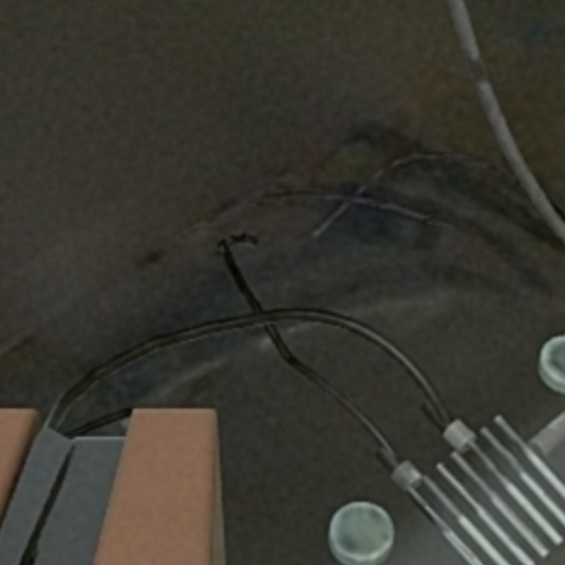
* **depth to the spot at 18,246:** 1.27 m
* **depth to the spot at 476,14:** 1.46 m
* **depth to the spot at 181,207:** 1.30 m
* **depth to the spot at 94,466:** 0.07 m
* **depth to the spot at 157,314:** 1.23 m
